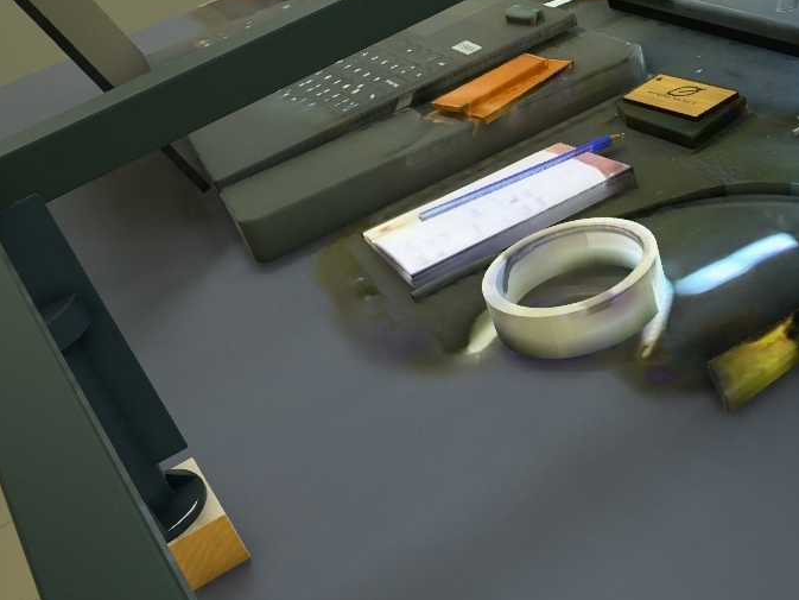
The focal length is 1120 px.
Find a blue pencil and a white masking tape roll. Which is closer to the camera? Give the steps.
Blue pencil: pixel (608, 143), depth ~ 69.0 cm
White masking tape roll: pixel (506, 275), depth ~ 56.8 cm
Compare the depths: 56.8 < 69.0
Closer to the camera: white masking tape roll
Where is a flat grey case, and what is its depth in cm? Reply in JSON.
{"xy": [790, 24], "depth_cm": 72.8}
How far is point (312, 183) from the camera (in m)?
0.700
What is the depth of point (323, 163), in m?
0.724
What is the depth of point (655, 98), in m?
0.710
